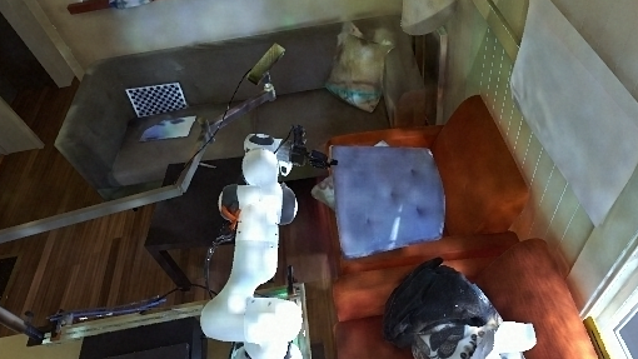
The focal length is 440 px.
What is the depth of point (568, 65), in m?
1.184
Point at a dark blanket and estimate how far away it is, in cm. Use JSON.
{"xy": [419, 307], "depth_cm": 142.5}
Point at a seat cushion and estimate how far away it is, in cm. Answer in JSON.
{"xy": [404, 182], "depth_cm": 164.8}
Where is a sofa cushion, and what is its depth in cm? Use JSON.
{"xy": [358, 76], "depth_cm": 252.2}
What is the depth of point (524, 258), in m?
1.454
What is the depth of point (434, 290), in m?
1.409
